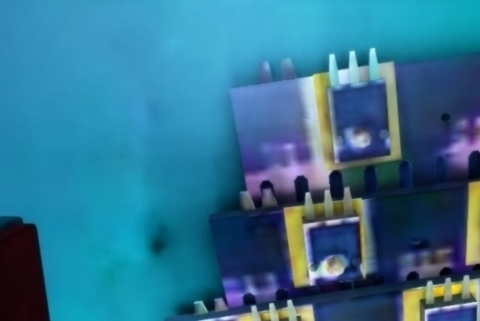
the surface at (441, 225) distance along gripper axis = 0.055 metres
axial distance tip to the surface at (310, 92) = 0.058 metres
sideways offset of the surface at (441, 225) from fingertips = Right by 0.045 metres
